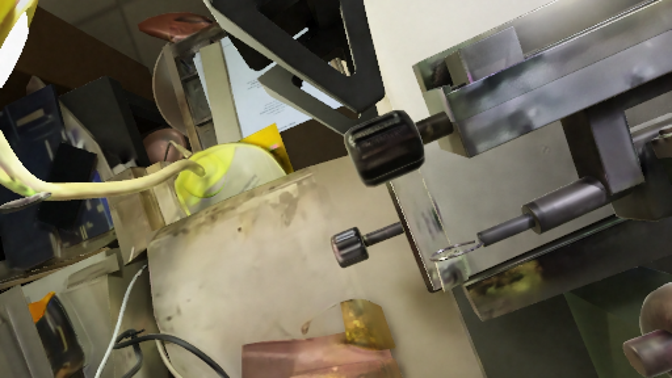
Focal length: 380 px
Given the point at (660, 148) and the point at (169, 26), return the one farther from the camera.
Of the point at (660, 148) and the point at (169, 26), the one with the larger depth is the point at (169, 26).

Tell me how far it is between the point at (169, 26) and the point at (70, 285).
The distance of the point at (169, 26) from the point at (70, 285) is about 54.8 centimeters.

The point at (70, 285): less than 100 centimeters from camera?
yes

